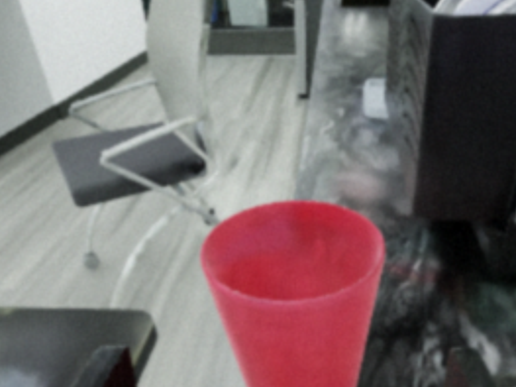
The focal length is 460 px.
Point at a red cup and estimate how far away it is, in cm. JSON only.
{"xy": [273, 313], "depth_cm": 16.4}
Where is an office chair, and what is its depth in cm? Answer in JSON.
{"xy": [152, 158], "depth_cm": 140.7}
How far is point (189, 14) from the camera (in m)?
1.321
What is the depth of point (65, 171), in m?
1.334
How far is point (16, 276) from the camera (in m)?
1.785
